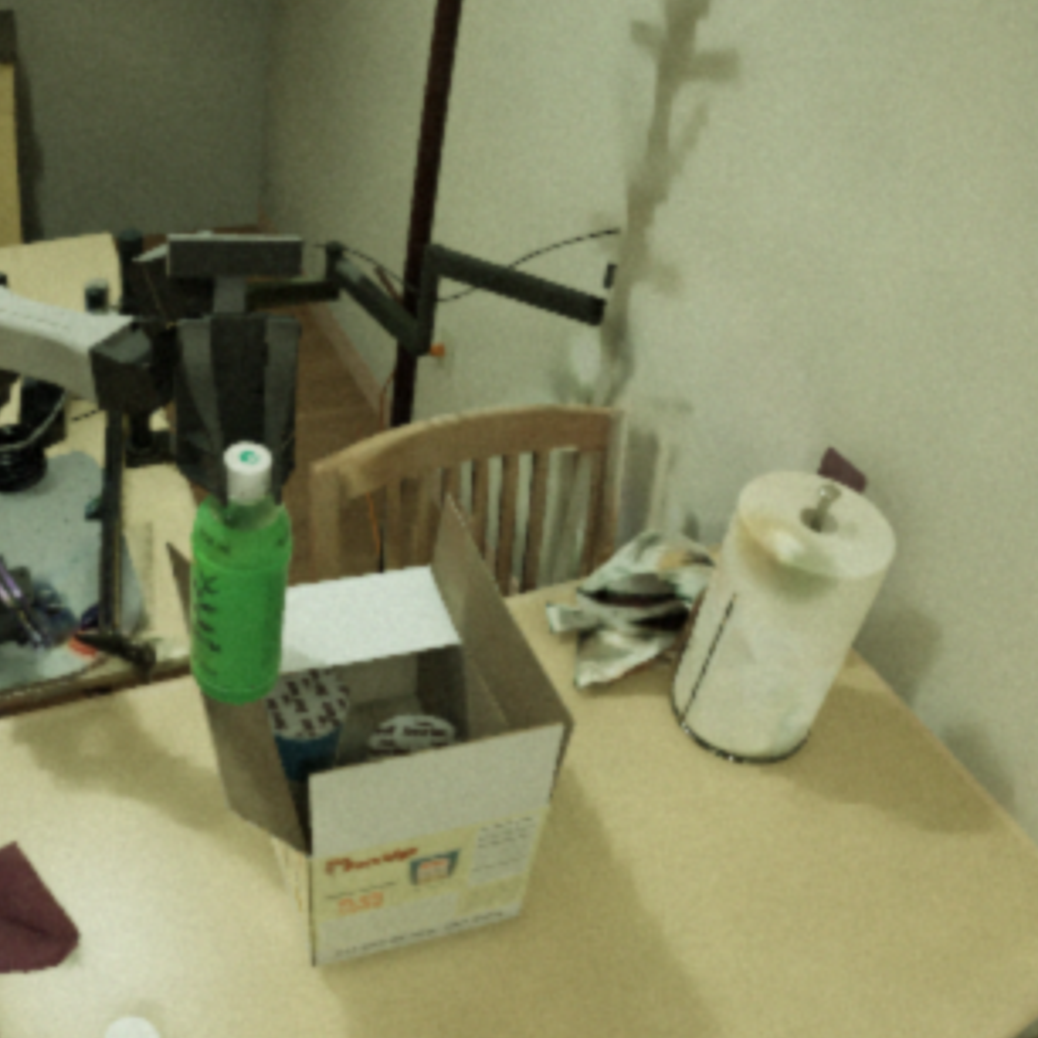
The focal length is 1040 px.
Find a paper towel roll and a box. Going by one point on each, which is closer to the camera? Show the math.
Paper towel roll: pixel (798, 568), depth ≈ 95.1 cm
Box: pixel (395, 876), depth ≈ 78.4 cm
Compare the depths: 78.4 < 95.1
Answer: box
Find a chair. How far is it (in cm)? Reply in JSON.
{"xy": [435, 442], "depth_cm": 135.4}
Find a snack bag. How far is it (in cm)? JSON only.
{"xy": [629, 619], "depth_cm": 127.4}
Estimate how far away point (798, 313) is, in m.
1.371
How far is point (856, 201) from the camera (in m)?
1.237
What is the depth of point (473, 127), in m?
2.104
